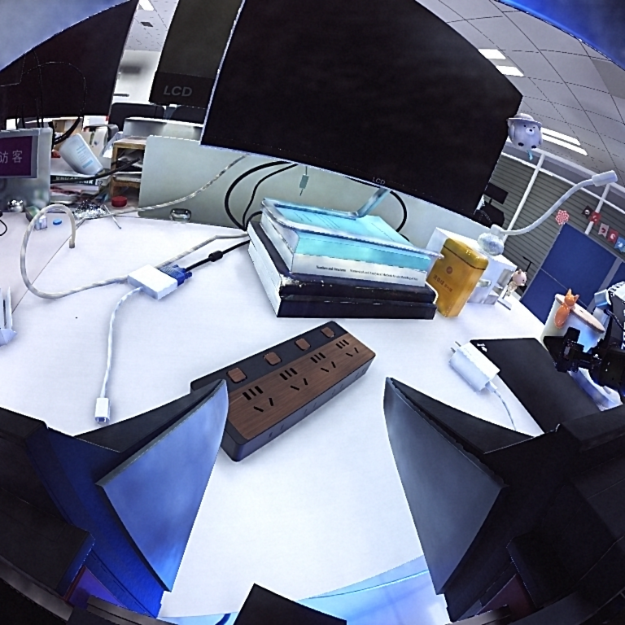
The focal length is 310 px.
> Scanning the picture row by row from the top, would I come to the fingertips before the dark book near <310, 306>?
no
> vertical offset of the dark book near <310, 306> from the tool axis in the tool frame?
down: 1.6 in
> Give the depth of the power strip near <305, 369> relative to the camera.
11.1 in
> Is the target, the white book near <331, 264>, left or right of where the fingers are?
right
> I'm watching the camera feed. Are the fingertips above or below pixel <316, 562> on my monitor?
above
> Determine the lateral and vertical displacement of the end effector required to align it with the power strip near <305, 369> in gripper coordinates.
left: 0.2 in and down: 2.8 in
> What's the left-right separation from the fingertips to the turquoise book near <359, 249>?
right: 2.7 in
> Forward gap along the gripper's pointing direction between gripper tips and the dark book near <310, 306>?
11.5 in
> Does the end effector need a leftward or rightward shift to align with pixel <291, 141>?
left
